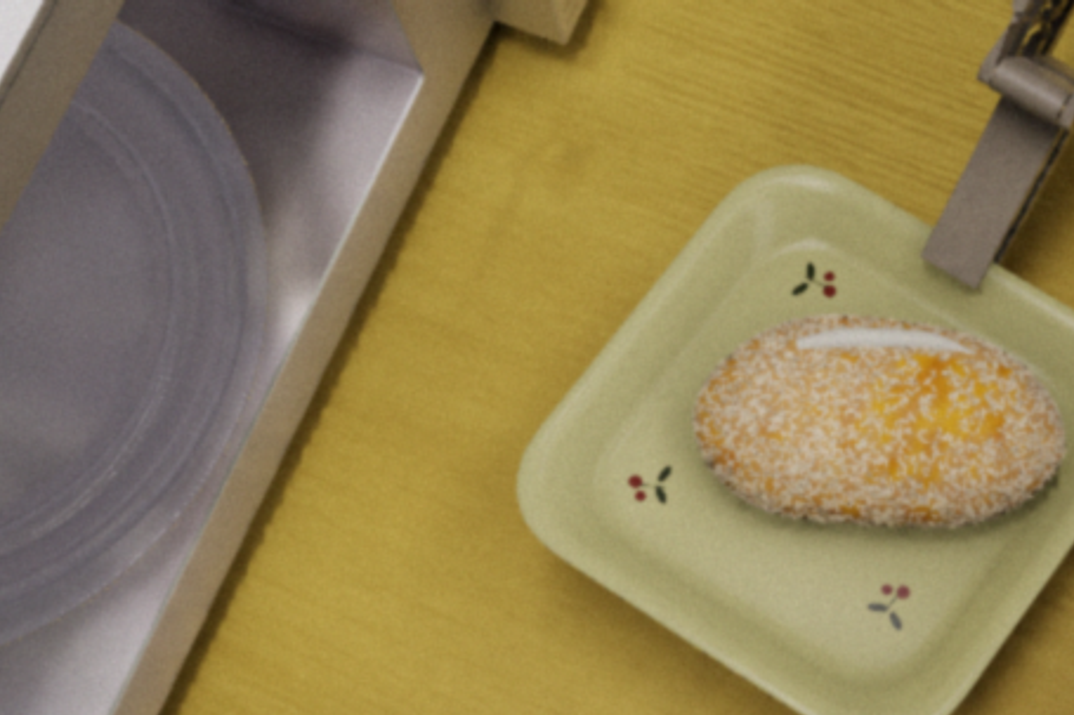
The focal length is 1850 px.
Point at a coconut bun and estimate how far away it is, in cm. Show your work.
Position in the image: (874, 409)
Edges: (694, 406), (1066, 437)
Size in pixels = √((1066 − 694)² + (437 − 406)²) = 373 px
Actual size ≈ 11.1 cm
Depth = focal length × actual size ÷ size in pixels = 1850 × 11.1 ÷ 373 = 55.1 cm
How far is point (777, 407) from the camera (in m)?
0.540
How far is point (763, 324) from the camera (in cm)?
59.0
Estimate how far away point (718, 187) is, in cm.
67.3
